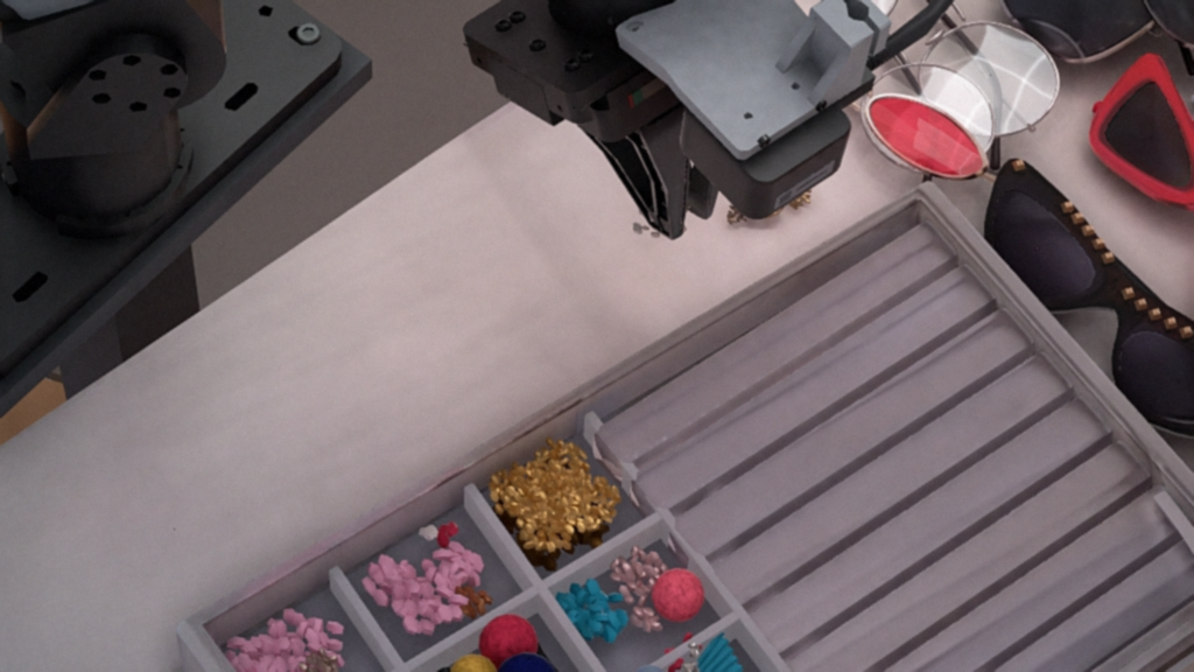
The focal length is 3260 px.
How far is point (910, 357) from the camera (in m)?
1.170
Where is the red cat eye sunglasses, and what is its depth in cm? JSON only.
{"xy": [1144, 146], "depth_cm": 123.0}
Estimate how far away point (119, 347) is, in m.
1.254
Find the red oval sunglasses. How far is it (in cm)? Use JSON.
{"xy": [950, 147], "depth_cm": 122.3}
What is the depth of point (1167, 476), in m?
1.140
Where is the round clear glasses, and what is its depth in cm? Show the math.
Location: (975, 120)
Opposite edges: (888, 71), (995, 124)
Size in the image = sqrt((995 - 888)^2 + (124 - 71)^2) = 119 px
Actual size ≈ 4.6 cm
Distance = focal length * actual size / size in the image = 3260 * 4.6 / 119 = 126.0 cm
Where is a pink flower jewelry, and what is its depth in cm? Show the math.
Location: (409, 593)
Opposite edges: (394, 610), (477, 554)
Size in the image = sqrt((477 - 394)^2 + (610 - 554)^2) = 100 px
Actual size ≈ 3.6 cm
Distance = focal length * actual size / size in the image = 3260 * 3.6 / 100 = 117.4 cm
